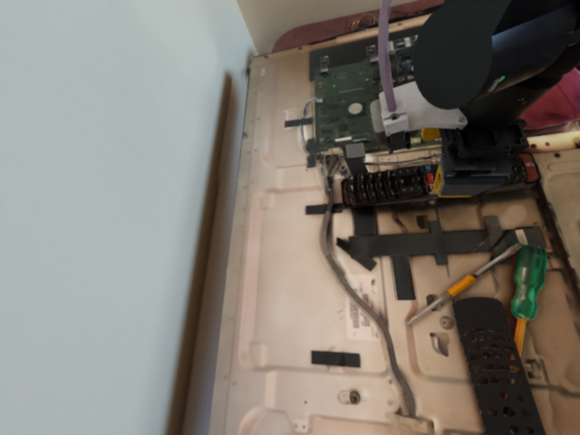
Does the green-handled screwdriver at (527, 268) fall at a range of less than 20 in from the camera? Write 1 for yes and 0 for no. 1
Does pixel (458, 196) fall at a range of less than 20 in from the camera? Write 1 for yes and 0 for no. 1
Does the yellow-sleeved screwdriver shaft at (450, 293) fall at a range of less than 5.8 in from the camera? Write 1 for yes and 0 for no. 0
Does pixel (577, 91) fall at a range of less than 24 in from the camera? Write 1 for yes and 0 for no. 1
